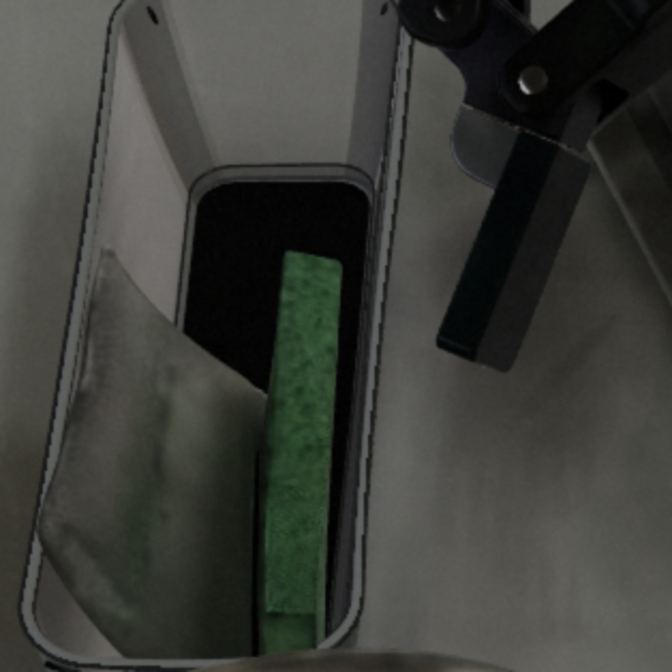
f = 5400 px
Depth of the grey sponge at (174, 540) from the viewer?
A) 2306 millimetres
B) 347 millimetres
C) 652 millimetres
D) 1226 millimetres
D
Say which is more distant from the camera: the surface at (204, 373) or the surface at (478, 240).
A) the surface at (204, 373)
B) the surface at (478, 240)
A
How much farther than the surface at (634, 33) is the surface at (617, 133) from the camera?
A) 976 millimetres
B) 507 millimetres
B
